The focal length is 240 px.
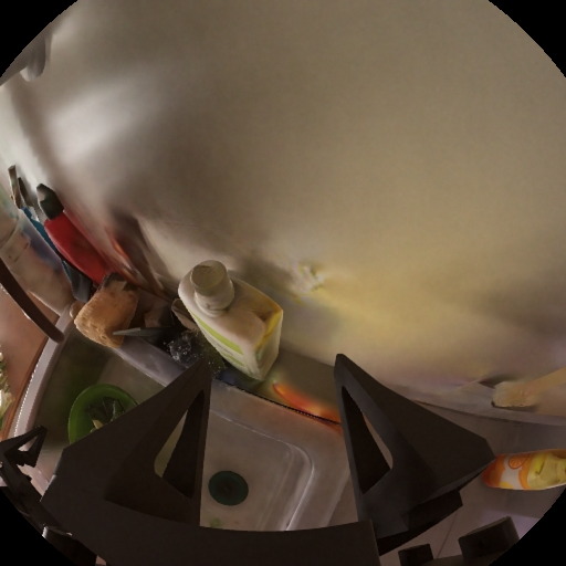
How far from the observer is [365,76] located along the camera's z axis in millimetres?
56

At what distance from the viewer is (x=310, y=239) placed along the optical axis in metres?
0.131

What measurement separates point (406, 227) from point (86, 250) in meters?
0.387

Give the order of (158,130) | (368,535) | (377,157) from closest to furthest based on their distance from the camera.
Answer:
(368,535) → (377,157) → (158,130)

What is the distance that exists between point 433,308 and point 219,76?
171 millimetres

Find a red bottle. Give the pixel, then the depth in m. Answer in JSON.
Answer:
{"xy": [91, 263], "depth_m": 0.280}

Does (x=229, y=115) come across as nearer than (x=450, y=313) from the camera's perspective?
Yes

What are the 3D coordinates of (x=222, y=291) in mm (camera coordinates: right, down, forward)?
(-40, 6, 158)

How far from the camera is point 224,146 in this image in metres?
0.100

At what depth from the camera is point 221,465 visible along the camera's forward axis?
0.323 meters

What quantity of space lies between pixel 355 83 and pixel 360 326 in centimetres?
16.7

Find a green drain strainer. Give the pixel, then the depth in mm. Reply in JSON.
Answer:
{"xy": [233, 484], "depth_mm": 304}

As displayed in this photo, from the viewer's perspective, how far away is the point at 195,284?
150 mm

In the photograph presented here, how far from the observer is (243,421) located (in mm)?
240

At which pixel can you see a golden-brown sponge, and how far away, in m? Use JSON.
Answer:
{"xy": [91, 322], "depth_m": 0.233}

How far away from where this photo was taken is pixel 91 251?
278mm

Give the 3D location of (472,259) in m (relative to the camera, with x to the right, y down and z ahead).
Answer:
(0.094, -0.012, 0.093)

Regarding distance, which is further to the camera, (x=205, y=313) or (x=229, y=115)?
(x=205, y=313)

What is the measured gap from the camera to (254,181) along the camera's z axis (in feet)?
0.367
